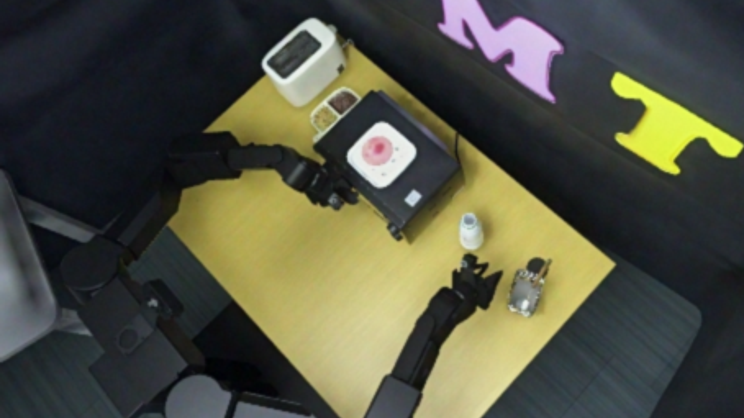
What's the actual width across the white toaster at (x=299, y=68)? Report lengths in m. 0.2 m
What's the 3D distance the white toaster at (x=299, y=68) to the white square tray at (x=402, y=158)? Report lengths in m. 0.4 m
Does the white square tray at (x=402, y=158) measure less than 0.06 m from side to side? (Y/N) N
